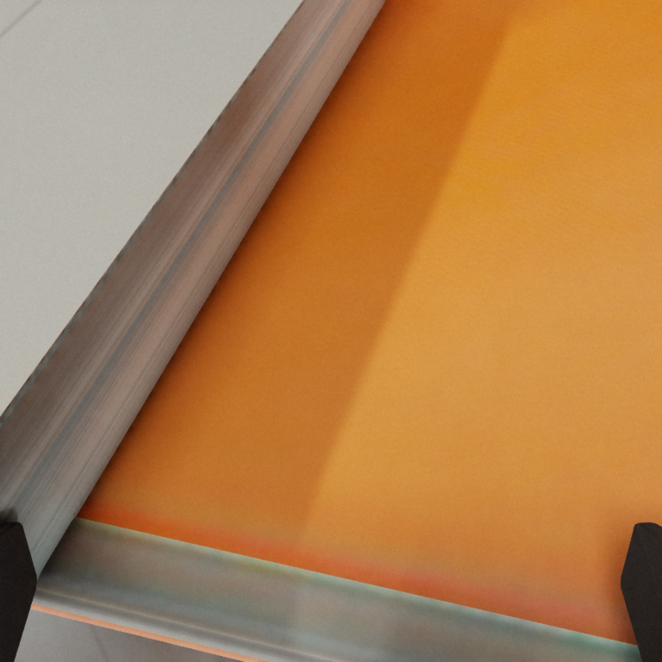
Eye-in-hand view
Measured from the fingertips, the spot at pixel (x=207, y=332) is 6.3 cm away.
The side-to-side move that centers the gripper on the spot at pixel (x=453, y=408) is 2.7 cm to the right.
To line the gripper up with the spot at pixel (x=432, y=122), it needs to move 2.9 cm to the right.
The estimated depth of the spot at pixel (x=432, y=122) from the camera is 19.1 cm.
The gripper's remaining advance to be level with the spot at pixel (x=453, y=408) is 3.9 cm.
